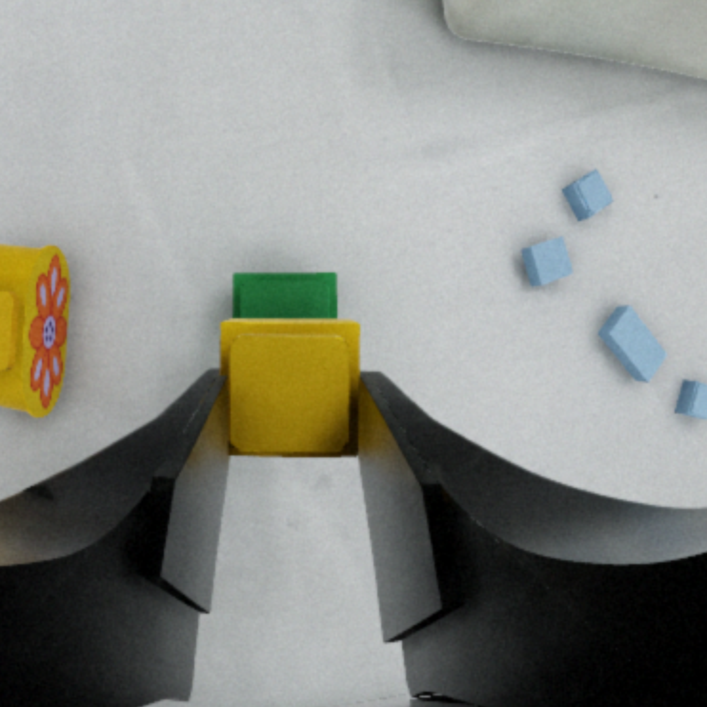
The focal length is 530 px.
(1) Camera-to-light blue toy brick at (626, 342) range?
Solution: About 206mm.
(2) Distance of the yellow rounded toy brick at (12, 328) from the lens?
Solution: About 145mm.
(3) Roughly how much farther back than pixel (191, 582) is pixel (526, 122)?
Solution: About 126mm.
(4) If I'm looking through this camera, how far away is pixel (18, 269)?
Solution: About 149mm.
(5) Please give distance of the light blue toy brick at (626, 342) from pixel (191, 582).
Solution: About 192mm.
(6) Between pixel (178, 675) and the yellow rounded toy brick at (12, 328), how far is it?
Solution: About 120mm.
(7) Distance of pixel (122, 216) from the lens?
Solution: About 187mm.
